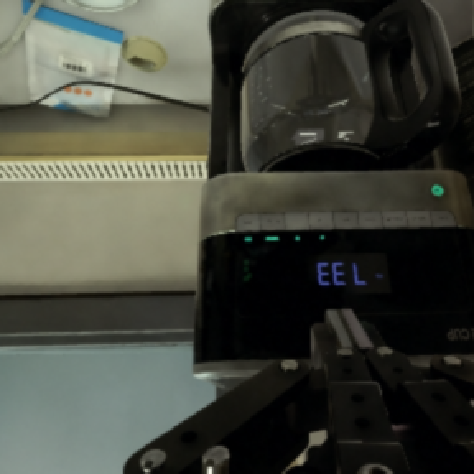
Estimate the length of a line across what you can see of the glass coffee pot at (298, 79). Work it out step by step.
Physical size: about 18.3 cm
Opposite edges: (240, 89), (457, 83)
Apparent size = sqrt((457 - 240)^2 + (89 - 83)^2) = 217 px
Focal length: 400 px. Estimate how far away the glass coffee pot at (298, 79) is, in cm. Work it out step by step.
Depth = focal length * physical size / apparent size = 400 * 18.3 / 217 = 33.7 cm
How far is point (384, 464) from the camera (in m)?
0.070
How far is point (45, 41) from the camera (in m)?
0.590
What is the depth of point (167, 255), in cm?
63.7
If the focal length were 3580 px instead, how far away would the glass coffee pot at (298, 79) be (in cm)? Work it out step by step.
Depth = focal length * physical size / apparent size = 3580 * 18.3 / 217 = 301.9 cm
